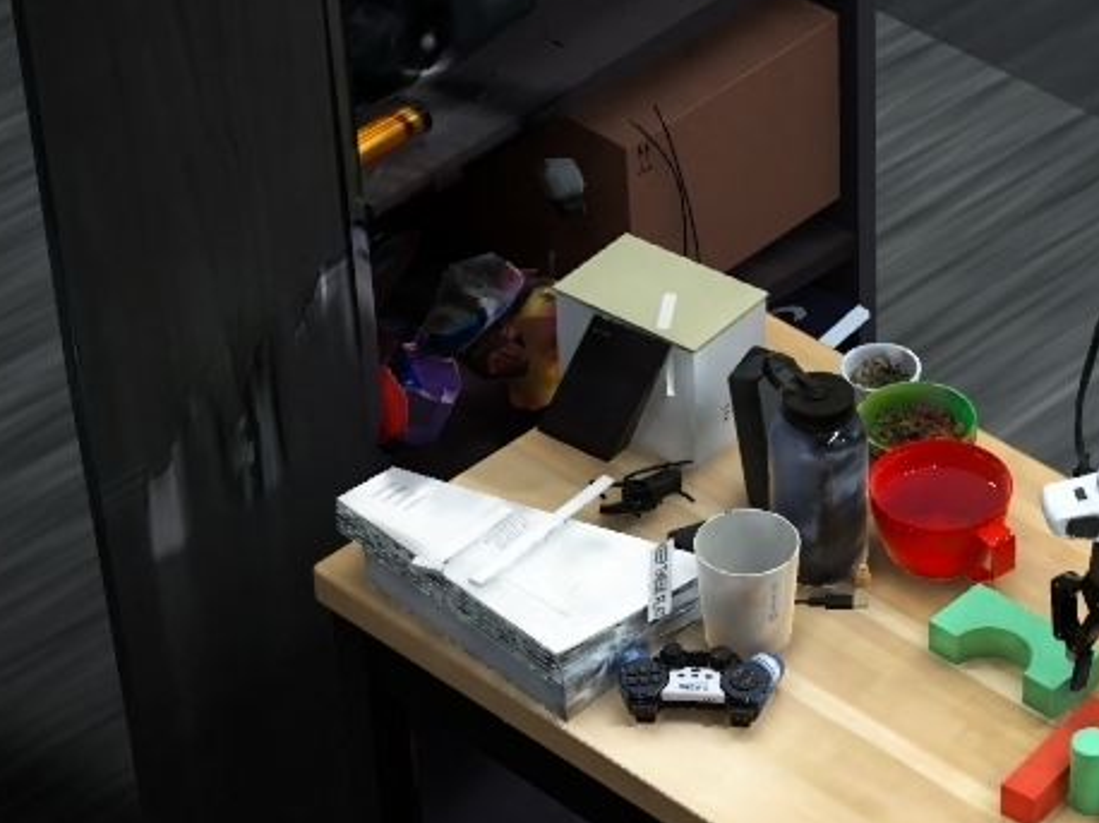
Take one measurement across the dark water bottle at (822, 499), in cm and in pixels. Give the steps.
True size ≈ 9.3 cm
Opposite edges: (770, 499), (868, 499)
Size in pixels = 868 - 770 = 98 px
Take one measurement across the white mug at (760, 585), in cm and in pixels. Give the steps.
True size ≈ 9.1 cm
Opposite edges: (698, 585), (796, 585)
Size in pixels = 796 - 698 = 98 px
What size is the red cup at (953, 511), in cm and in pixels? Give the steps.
True size ≈ 13.0 cm
Opposite edges: (871, 511), (1007, 511)
Size in pixels = 1007 - 871 = 136 px
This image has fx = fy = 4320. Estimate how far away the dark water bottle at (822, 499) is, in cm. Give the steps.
Distance from the camera = focal length × true size / size in pixels = 4320 × 9.3 / 98 = 410.0 cm
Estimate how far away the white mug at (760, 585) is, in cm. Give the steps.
Distance from the camera = focal length × true size / size in pixels = 4320 × 9.1 / 98 = 401.1 cm
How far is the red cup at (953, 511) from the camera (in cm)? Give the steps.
Distance from the camera = focal length × true size / size in pixels = 4320 × 13.0 / 136 = 412.9 cm
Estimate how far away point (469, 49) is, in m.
4.58
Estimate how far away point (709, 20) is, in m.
4.69
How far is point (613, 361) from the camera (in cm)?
418.5
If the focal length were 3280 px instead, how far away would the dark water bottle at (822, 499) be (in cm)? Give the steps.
Distance from the camera = focal length × true size / size in pixels = 3280 × 9.3 / 98 = 311.3 cm
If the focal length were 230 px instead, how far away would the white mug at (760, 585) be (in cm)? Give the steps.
Distance from the camera = focal length × true size / size in pixels = 230 × 9.1 / 98 = 21.4 cm
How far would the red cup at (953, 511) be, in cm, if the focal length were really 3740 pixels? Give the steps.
Distance from the camera = focal length × true size / size in pixels = 3740 × 13.0 / 136 = 357.5 cm
